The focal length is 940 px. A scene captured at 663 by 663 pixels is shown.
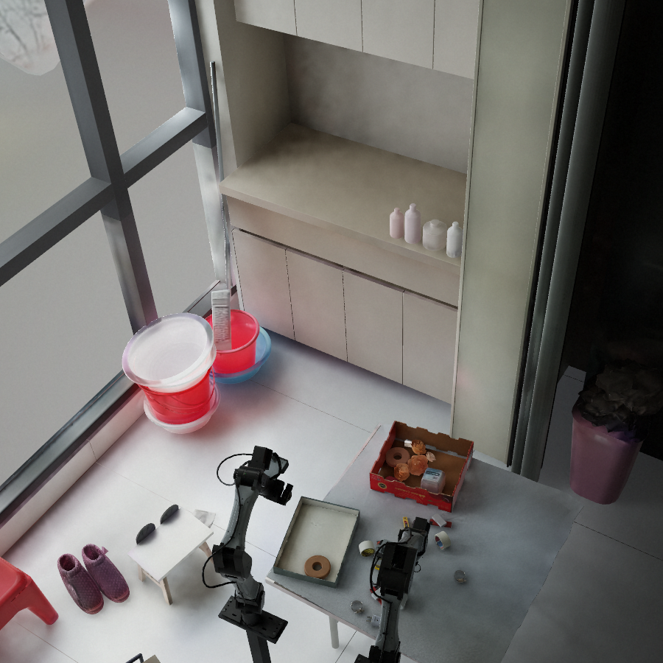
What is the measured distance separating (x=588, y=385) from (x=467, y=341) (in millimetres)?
495

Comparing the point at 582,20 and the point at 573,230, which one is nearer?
the point at 582,20

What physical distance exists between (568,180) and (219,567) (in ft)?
5.091

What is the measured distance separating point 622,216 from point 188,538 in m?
2.020

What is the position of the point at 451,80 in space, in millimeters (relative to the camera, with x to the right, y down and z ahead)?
(486, -1019, 3851)

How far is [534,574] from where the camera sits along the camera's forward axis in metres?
3.043

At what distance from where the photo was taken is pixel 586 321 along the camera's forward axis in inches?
167.00

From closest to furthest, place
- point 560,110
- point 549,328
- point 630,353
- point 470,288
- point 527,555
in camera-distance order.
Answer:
1. point 560,110
2. point 527,555
3. point 549,328
4. point 470,288
5. point 630,353

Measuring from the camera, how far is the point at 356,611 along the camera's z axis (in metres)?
2.974

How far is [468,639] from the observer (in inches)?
113.87

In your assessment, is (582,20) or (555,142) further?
(555,142)

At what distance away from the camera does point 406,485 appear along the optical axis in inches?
130.94

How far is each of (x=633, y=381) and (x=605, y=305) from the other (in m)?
0.333

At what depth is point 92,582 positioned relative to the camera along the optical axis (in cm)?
366.1

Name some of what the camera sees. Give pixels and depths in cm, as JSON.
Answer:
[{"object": "footstool", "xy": [178, 541], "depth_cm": 363.0}, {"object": "grey green tray", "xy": [307, 539], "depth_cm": 317.3}]

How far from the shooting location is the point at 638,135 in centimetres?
316.8

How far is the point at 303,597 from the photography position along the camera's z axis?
3.028 m

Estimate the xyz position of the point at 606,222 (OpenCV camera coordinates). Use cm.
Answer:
(112.2, -44.3, 386.1)
